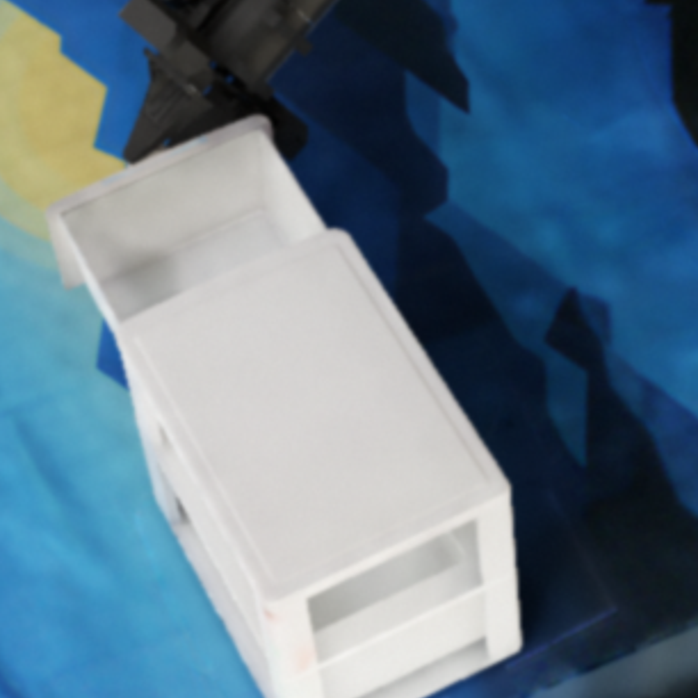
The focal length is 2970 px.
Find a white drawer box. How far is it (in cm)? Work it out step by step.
Pixel: (206, 274)
Opposite edges: (148, 155), (439, 689)
Size in pixels = √((439 − 148)² + (689 − 155)²) = 608 px
Real size ≈ 40.9 cm
Distance from the camera = focal length × real size ÷ size in pixels = 2970 × 40.9 ÷ 608 = 199.8 cm
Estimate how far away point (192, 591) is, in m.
2.039
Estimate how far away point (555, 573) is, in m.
2.014
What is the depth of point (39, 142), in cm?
230.6
